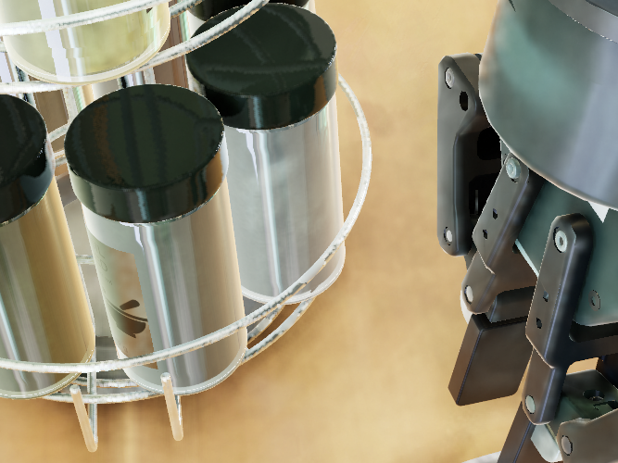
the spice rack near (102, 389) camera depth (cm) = 45.5
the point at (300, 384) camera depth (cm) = 45.5
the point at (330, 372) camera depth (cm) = 45.7
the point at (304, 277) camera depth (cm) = 41.8
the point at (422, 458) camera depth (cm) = 43.1
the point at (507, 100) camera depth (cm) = 30.8
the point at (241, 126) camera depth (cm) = 39.3
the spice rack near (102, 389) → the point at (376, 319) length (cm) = 9.6
